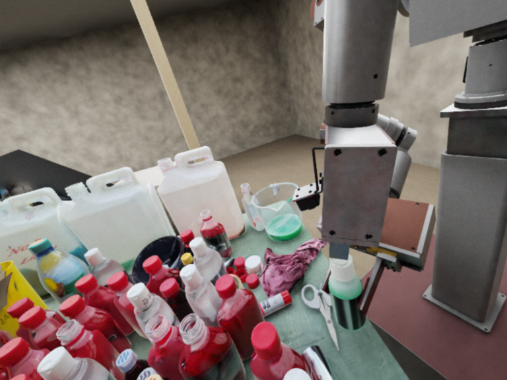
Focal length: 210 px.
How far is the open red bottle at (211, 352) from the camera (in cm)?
30.2
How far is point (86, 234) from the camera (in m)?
0.576
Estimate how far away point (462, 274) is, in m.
0.651
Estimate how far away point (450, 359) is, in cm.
62.3
